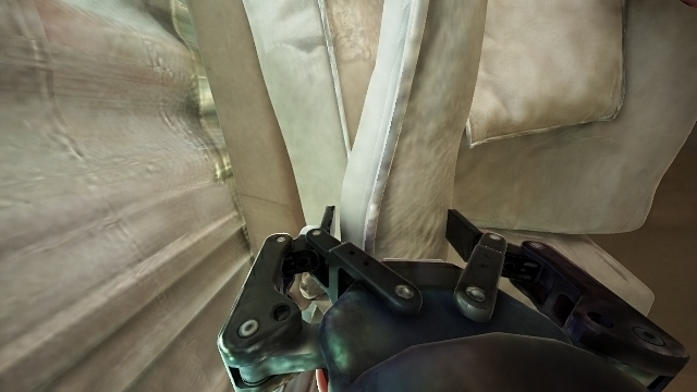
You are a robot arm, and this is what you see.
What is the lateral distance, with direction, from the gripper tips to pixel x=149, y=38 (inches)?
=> left by 12.3in
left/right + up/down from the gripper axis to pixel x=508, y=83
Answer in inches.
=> right by 9.5in, up by 5.0in
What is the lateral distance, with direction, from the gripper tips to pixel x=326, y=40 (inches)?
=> left by 2.3in
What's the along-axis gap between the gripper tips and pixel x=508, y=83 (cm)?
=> 23.8cm
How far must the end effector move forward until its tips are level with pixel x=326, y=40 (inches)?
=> 5.1in
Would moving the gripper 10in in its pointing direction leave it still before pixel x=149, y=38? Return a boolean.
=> false
